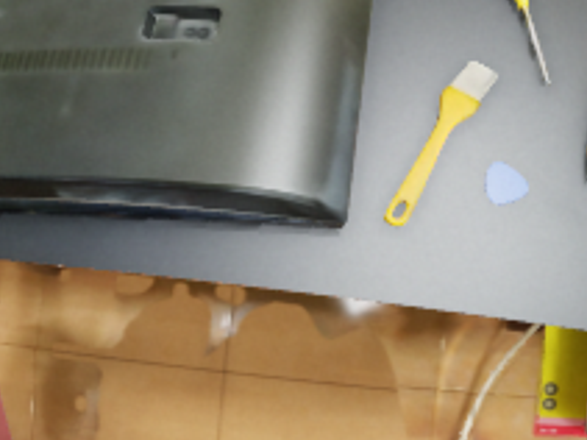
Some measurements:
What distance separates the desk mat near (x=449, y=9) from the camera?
about 38.6 cm

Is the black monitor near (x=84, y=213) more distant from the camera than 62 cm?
no

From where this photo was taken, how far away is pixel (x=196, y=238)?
about 35.6 cm

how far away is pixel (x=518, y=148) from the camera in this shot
about 36.3 cm

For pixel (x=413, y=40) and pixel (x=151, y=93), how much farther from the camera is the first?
about 5.6 cm

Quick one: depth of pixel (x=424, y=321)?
about 104.0 cm

